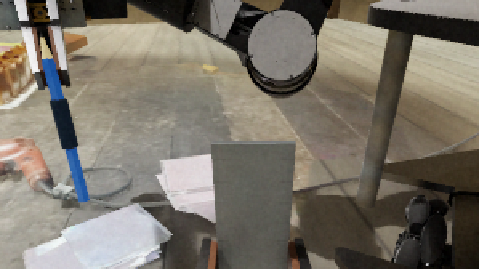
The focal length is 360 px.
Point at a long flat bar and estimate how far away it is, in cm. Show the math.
Location: (247, 245)
Edges: (216, 230), (289, 230)
Span in pixels = 289 - 216 = 73 px
Physical span ≈ 3.2 cm
Depth = focal length * physical span / span in pixels = 360 * 3.2 / 73 = 15.8 cm
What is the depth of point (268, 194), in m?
0.146
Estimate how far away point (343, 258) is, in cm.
30.2
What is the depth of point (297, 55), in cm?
38.9
